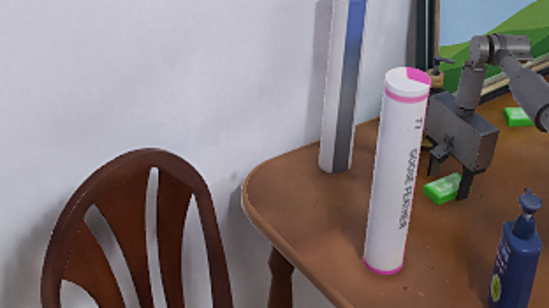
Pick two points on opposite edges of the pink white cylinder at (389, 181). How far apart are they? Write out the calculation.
Physical size: about 7.0 cm
Edge pixels: (373, 179), (415, 185)
Size in the image = sqrt((415 - 373)^2 + (185 - 179)^2) = 42 px
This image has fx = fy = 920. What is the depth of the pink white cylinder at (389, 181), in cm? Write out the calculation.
Depth = focal length * physical size / size in the image = 920 * 7.0 / 42 = 153.3 cm
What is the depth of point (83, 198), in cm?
141.8
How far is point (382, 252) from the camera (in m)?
1.585
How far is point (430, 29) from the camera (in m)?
1.889
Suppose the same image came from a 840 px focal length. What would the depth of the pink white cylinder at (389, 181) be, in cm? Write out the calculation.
Depth = focal length * physical size / size in the image = 840 * 7.0 / 42 = 140.0 cm
